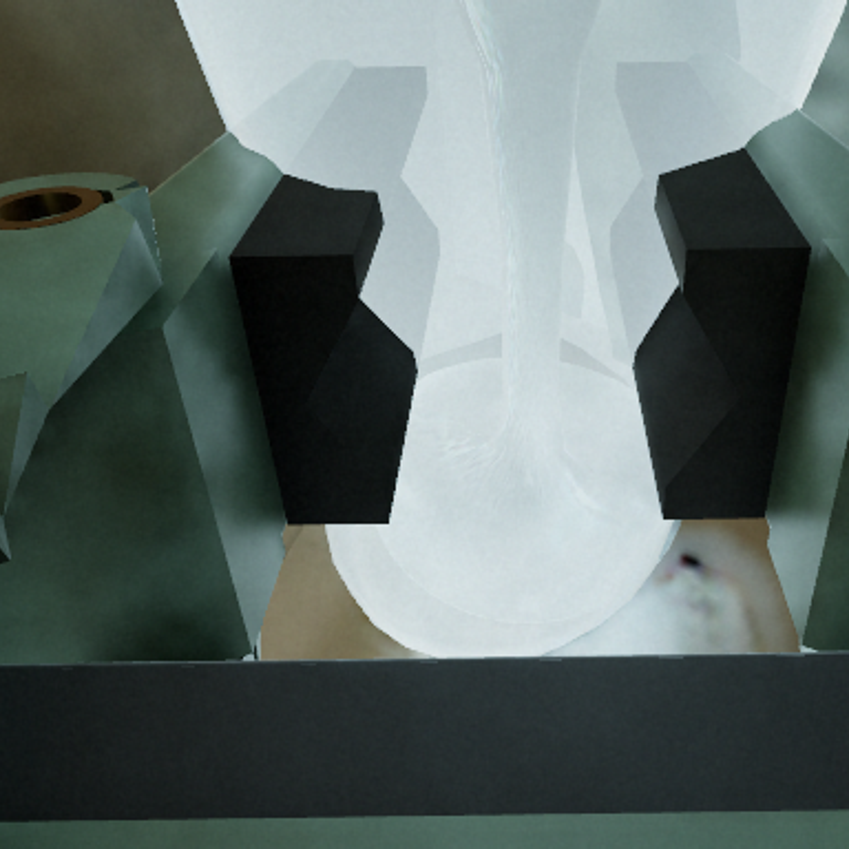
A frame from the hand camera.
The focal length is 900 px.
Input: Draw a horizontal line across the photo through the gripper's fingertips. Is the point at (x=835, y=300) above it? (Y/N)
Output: N
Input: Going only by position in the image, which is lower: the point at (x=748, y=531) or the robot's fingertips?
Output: the point at (x=748, y=531)
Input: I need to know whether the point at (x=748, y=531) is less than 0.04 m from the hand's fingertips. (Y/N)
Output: N
